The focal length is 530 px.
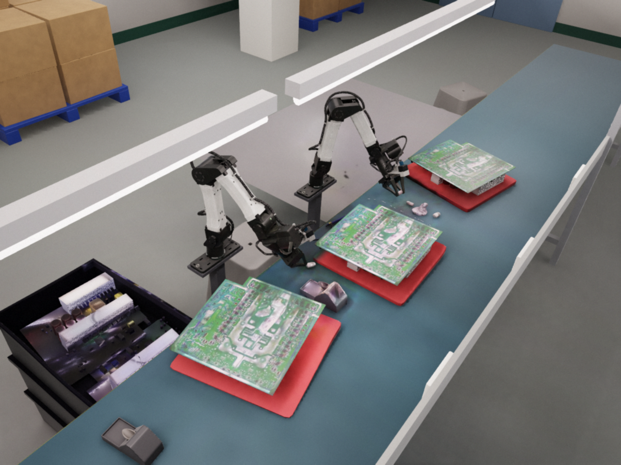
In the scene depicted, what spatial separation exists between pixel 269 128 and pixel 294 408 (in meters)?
2.19

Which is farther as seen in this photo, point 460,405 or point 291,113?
point 291,113

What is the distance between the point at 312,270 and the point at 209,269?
0.37 meters

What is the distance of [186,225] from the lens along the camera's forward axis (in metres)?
3.31

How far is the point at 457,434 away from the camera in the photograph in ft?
7.50

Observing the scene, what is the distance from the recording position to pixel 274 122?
338.4 centimetres

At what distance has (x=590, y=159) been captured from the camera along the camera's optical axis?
96.60 inches

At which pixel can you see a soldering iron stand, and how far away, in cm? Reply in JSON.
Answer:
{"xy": [329, 296], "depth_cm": 175.5}

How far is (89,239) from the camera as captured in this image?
316.9 centimetres

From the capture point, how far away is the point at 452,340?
5.608 ft

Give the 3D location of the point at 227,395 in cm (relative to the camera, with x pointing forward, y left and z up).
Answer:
(151.2, 23.9, -46.8)

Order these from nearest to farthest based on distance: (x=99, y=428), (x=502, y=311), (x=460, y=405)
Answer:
(x=99, y=428) → (x=460, y=405) → (x=502, y=311)

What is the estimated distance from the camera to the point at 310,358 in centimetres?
160.8

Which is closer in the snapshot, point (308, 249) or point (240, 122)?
point (240, 122)

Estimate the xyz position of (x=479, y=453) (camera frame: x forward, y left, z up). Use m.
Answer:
(2.225, -0.715, -0.936)

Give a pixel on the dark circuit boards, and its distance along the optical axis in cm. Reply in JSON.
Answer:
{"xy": [99, 313], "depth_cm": 191.2}

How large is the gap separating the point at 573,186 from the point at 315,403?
151.6cm

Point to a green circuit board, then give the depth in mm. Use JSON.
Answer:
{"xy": [259, 354], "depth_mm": 1528}

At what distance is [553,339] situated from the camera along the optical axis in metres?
2.74

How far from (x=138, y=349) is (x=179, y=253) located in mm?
1266
